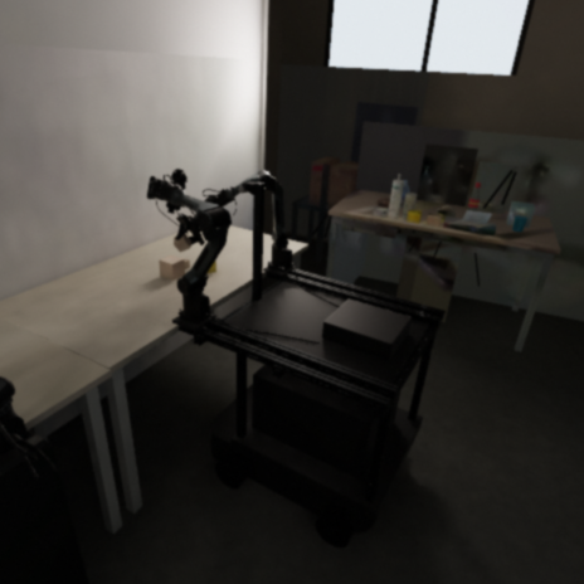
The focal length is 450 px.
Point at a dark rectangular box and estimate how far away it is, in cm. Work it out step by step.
Position in the image: (349, 330)
Endpoints: (331, 315), (403, 340)
Span in the image = √((403 − 331)² + (340 − 315)²) = 76 px
Real span ≈ 27.5 cm
Depth = focal length × real span / span in the image = 450 × 27.5 / 76 = 162.8 cm
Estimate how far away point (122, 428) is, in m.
1.63
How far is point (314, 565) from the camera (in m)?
1.67
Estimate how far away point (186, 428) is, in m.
2.26
